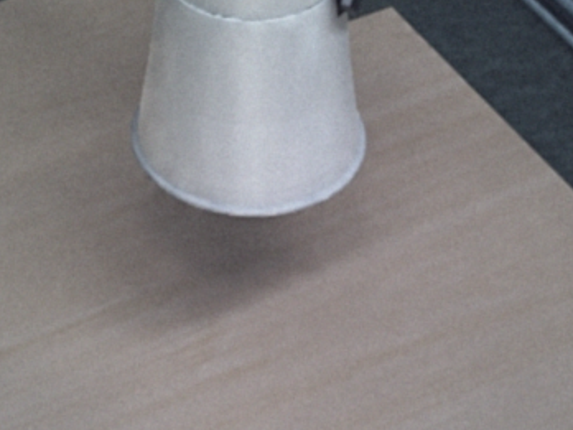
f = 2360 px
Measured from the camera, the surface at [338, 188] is 86.0 centimetres away.
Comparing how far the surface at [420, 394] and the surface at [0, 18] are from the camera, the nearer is the surface at [420, 394].
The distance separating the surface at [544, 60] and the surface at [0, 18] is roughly 123.2 centimetres.
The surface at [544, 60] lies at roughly 219.8 centimetres from the camera.
